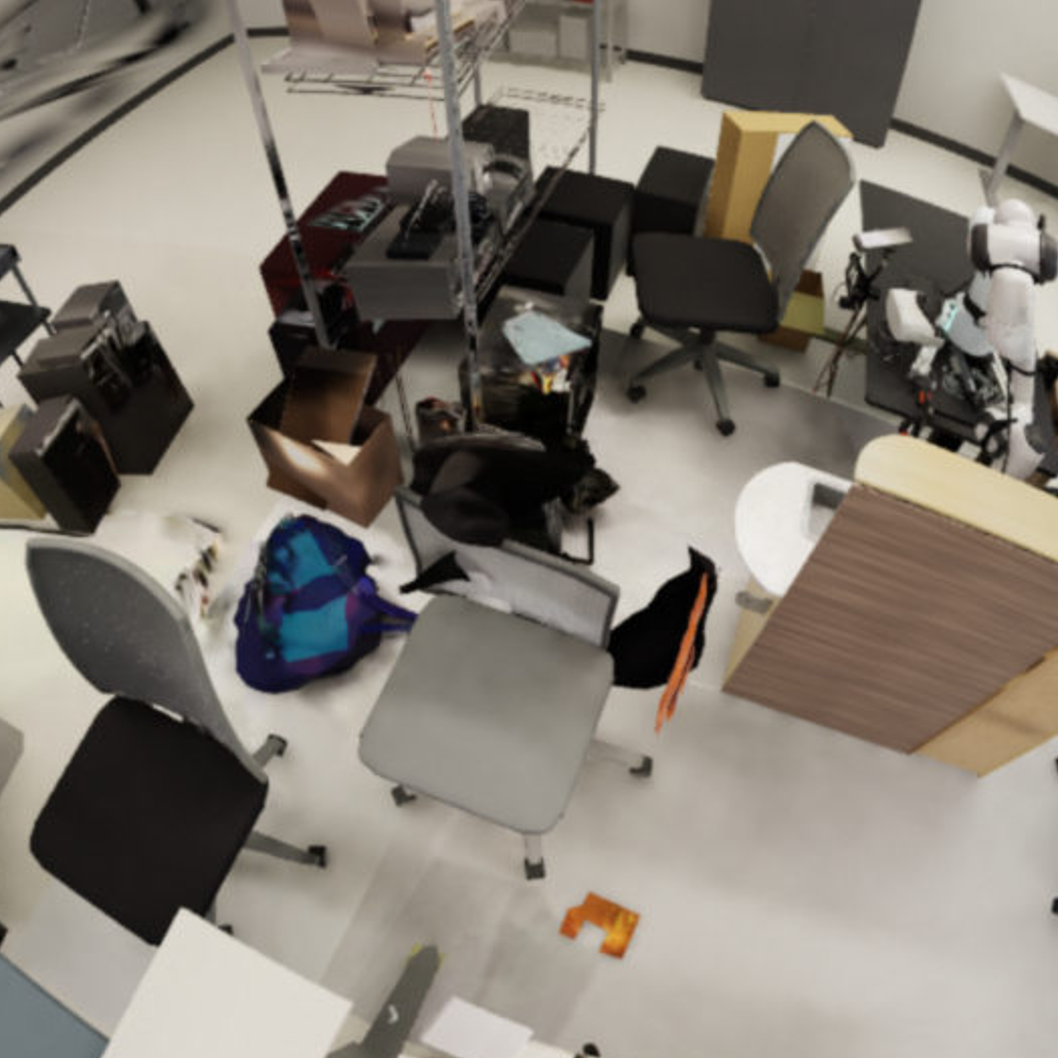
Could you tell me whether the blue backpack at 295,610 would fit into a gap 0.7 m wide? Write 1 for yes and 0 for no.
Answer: 1
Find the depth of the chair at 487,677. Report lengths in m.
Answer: ~1.57 m
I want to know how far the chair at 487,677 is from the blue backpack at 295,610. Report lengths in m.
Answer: ~0.75 m
